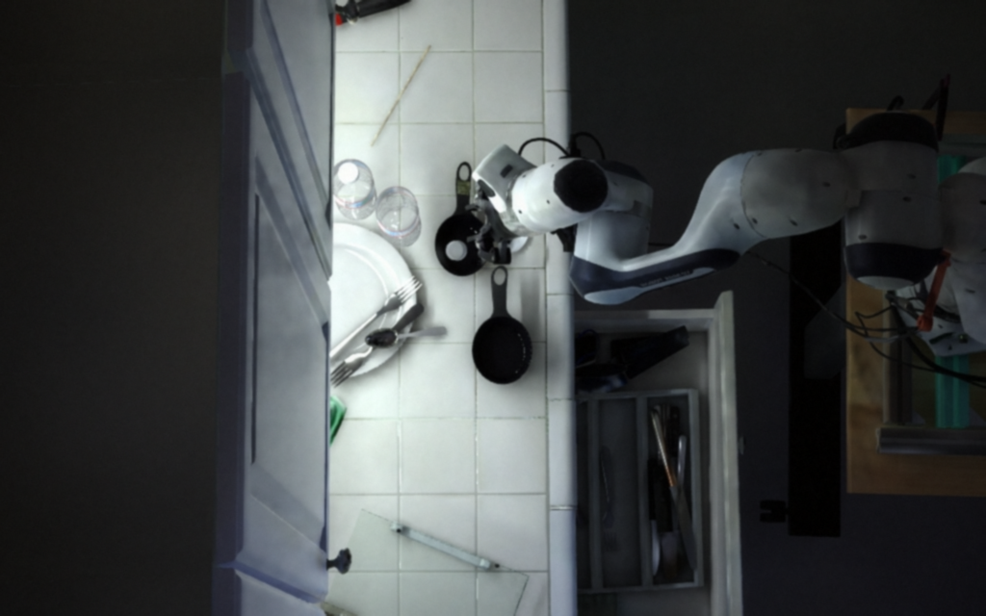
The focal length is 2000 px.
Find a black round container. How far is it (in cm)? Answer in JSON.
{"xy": [458, 229], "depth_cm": 298.2}
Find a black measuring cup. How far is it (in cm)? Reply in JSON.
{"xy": [498, 359], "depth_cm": 293.5}
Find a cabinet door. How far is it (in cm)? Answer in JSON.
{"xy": [283, 530], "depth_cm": 185.7}
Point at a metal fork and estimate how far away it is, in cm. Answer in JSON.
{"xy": [392, 301], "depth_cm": 294.3}
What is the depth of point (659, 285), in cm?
259.7
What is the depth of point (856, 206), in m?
2.423
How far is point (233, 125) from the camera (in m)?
1.583
